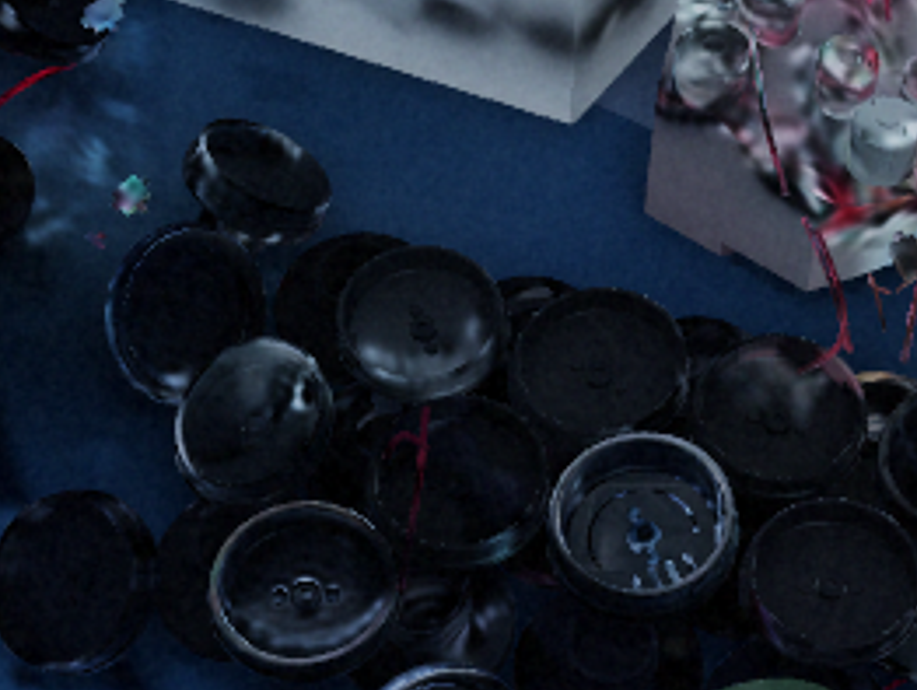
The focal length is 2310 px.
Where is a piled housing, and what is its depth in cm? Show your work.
Location: (285, 621)
Opposite edges: (304, 501), (304, 682)
Apparent size = 682 - 501 = 181 px
Physical size ≈ 5.7 cm
Distance from the camera = focal length * physical size / apparent size = 2310 * 5.7 / 181 = 72.7 cm
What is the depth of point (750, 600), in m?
0.72
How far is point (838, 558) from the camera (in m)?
0.75
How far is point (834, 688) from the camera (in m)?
0.73
